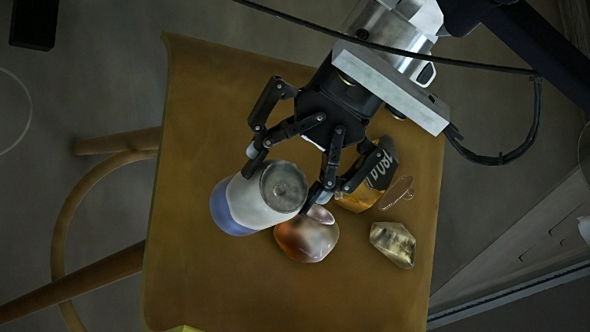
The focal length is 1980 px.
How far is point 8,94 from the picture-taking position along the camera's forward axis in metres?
2.747

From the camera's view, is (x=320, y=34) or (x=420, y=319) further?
(x=320, y=34)

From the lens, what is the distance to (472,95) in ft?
10.133

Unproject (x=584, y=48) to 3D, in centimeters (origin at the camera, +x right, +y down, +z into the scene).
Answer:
(45.7, -18.6, 313.1)

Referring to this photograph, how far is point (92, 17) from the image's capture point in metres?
2.832

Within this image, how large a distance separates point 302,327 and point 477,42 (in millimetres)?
1027

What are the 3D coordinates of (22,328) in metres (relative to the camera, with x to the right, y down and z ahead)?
(-0.368, 0.219, 2.675)

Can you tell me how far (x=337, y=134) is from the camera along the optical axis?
6.608 feet

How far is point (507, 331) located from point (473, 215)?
1.632 ft

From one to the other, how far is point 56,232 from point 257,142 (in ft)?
1.897

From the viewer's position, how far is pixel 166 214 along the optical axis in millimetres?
2157

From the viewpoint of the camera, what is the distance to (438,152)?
2.324m

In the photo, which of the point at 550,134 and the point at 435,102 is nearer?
the point at 435,102

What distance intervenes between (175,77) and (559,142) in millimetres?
1095

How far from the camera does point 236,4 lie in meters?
2.941

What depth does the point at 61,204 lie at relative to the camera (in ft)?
8.997

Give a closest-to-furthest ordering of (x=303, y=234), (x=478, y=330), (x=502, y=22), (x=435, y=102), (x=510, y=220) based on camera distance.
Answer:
(x=502, y=22) < (x=435, y=102) < (x=303, y=234) < (x=478, y=330) < (x=510, y=220)
